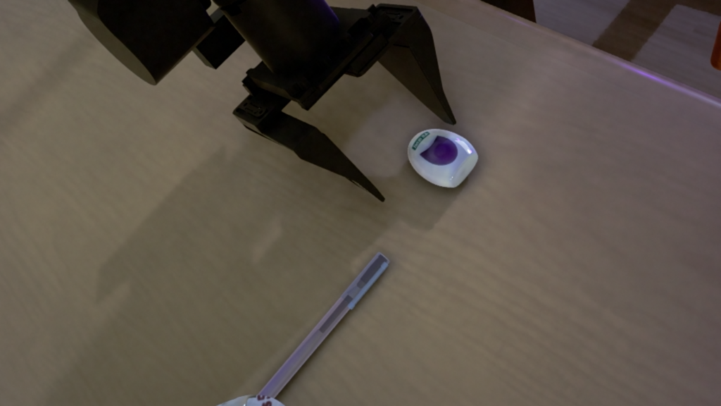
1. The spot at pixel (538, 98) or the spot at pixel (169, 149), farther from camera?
the spot at pixel (169, 149)
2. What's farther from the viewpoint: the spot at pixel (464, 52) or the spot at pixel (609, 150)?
the spot at pixel (464, 52)
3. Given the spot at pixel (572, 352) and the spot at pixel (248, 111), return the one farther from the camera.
the spot at pixel (248, 111)
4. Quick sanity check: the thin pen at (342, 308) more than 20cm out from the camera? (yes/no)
yes
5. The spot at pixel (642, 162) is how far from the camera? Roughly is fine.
43cm
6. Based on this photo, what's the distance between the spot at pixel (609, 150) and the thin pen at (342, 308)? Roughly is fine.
21cm
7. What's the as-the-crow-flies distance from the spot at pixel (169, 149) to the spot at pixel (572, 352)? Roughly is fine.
38cm
